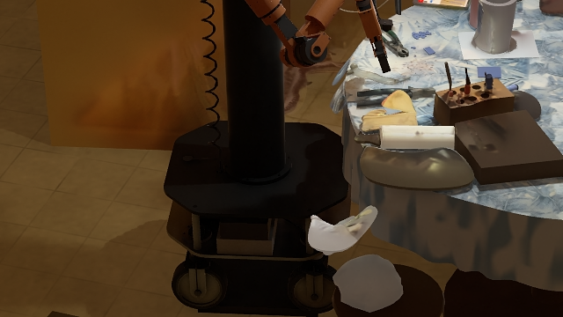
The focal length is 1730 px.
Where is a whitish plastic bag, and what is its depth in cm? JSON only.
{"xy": [354, 277], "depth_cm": 420.5}
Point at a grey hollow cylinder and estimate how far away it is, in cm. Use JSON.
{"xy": [495, 28], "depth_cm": 461.1}
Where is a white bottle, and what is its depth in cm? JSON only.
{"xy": [390, 134], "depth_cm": 425.5}
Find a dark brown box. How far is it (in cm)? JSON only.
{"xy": [500, 152], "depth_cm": 417.3}
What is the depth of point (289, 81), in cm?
598.7
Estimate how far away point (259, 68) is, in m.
4.582
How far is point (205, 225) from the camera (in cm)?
483.9
